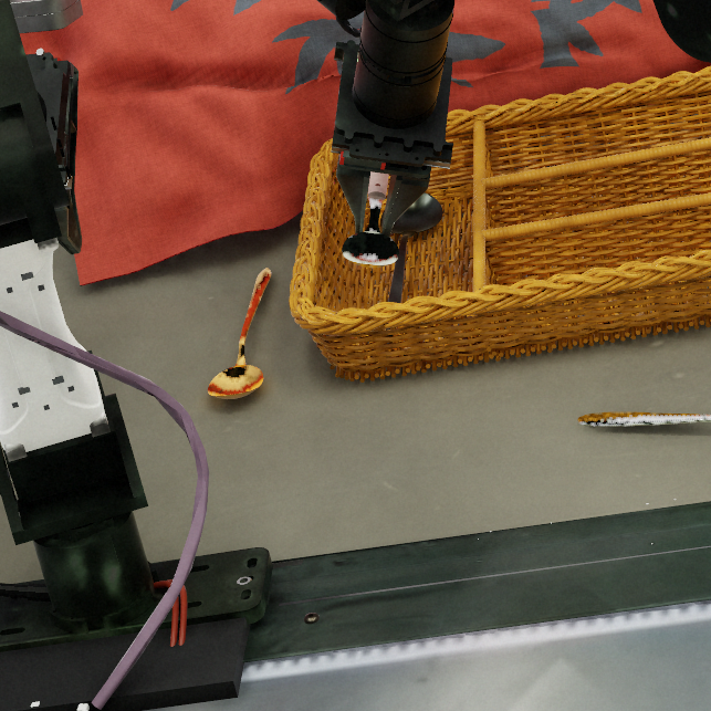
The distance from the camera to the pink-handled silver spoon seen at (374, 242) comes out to 2.29 meters.
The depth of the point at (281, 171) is 2.46 meters.
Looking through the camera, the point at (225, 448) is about 2.21 meters away.
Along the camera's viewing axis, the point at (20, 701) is 1.96 meters out.
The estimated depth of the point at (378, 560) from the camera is 2.04 meters.
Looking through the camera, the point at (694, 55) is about 1.95 meters away.
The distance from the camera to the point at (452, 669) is 1.92 meters.
